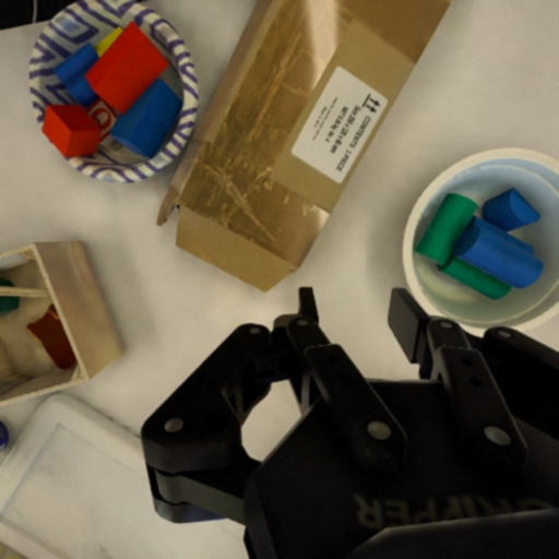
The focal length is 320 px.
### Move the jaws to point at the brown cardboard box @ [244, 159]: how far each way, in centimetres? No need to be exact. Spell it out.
left by seven centimetres, up by seven centimetres

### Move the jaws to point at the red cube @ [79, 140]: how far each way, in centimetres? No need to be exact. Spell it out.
left by twenty-one centimetres, up by eight centimetres

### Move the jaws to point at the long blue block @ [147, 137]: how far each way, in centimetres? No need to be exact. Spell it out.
left by sixteen centimetres, up by nine centimetres

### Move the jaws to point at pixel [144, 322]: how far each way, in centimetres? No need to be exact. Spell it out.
left by nineteen centimetres, down by ten centimetres

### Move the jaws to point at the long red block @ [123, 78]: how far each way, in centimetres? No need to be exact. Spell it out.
left by seventeen centimetres, up by thirteen centimetres

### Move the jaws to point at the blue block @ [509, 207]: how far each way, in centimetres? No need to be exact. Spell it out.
right by sixteen centimetres, up by three centimetres

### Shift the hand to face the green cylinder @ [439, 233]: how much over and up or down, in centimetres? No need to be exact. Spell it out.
right by ten centimetres, up by one centimetre

